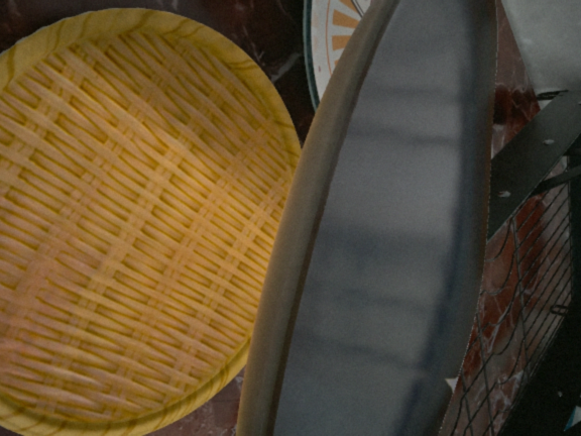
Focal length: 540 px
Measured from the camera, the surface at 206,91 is 23.6 centimetres away.
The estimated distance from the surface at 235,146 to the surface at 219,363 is 10.6 centimetres.
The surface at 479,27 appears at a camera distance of 19.8 centimetres.
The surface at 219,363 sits 26.6 centimetres from the camera.
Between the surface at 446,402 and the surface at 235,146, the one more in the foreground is the surface at 446,402.
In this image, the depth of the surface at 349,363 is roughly 14.1 centimetres.
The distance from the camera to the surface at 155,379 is 24.5 centimetres.
